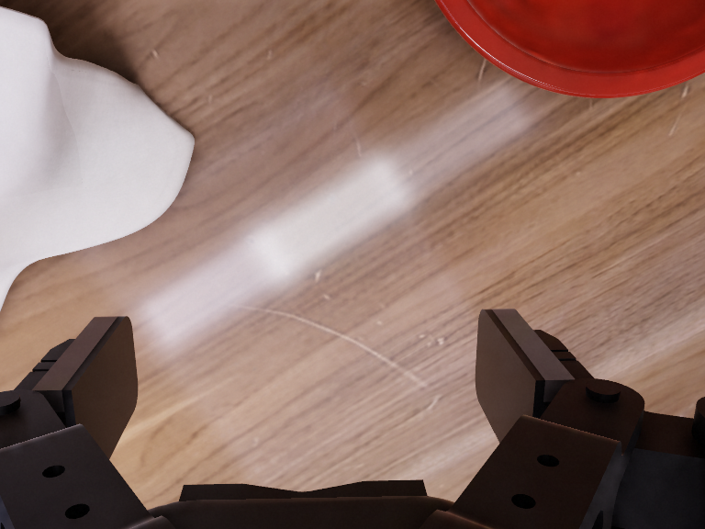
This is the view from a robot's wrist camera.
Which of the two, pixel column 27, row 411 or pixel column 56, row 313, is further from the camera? Pixel column 56, row 313
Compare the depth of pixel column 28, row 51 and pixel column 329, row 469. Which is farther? Pixel column 329, row 469
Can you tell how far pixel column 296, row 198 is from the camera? 0.325 metres
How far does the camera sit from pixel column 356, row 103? 0.315 metres
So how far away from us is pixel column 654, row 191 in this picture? 0.337 metres
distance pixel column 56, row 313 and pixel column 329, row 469 0.168 metres
